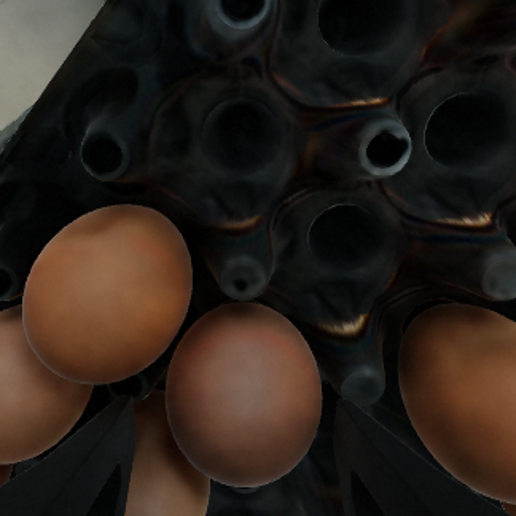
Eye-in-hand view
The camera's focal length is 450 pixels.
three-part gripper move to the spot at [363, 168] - right: 2.8cm, up: 5.9cm, forward: 1.2cm
